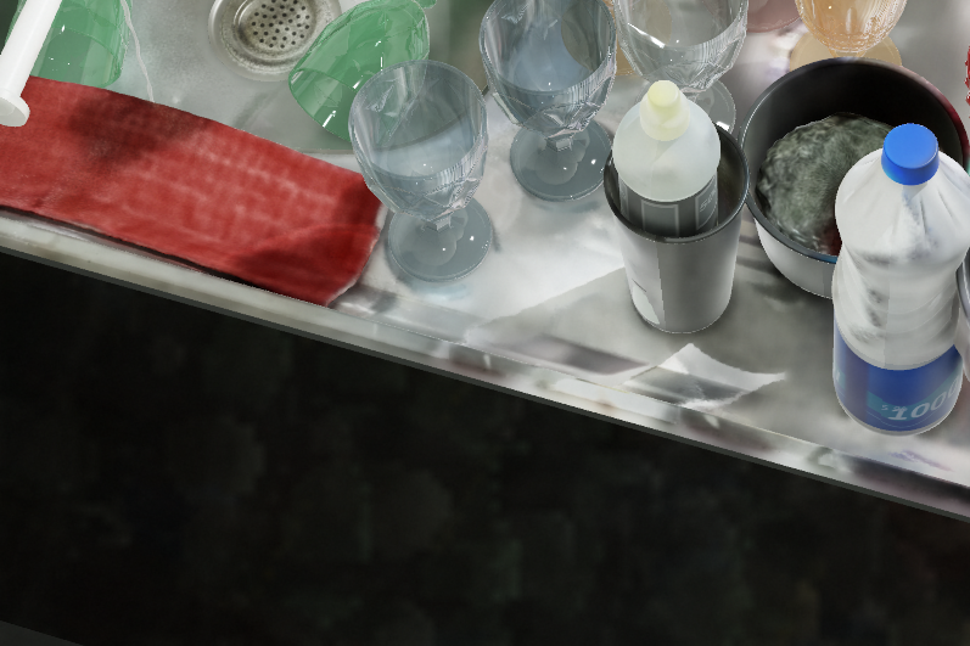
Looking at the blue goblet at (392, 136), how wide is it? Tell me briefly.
Just about 7 centimeters.
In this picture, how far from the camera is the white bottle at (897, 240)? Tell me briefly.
Looks like 159 centimeters.
